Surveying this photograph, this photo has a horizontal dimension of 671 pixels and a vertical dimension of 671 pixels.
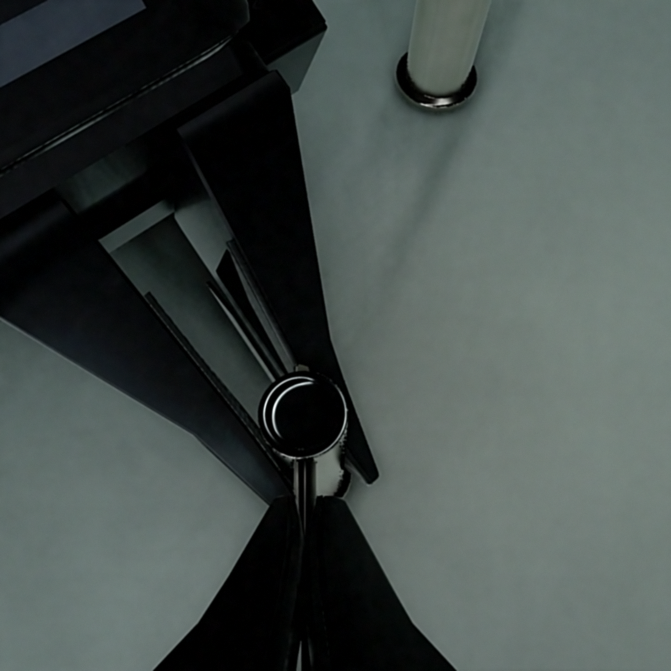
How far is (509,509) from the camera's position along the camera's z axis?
15.6 centimetres

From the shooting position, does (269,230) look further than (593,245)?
No

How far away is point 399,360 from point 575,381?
47mm

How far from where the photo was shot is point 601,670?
144 millimetres

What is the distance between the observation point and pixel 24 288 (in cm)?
9.6

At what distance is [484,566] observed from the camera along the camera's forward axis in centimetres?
15.2

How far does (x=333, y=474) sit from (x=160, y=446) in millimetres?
58

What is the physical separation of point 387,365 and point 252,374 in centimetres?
3.6

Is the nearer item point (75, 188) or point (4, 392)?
point (75, 188)

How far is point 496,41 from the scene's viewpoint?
8.20 inches

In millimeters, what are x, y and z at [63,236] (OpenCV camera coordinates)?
(-41, -15, 97)

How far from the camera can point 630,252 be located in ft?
0.60

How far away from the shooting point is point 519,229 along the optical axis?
7.24 inches

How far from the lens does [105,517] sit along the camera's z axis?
154 mm

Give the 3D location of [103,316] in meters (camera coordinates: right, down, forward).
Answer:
(-0.037, -0.003, 0.102)

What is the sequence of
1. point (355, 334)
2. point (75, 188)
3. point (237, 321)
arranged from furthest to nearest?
point (355, 334)
point (237, 321)
point (75, 188)

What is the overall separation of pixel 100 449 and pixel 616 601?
0.424ft
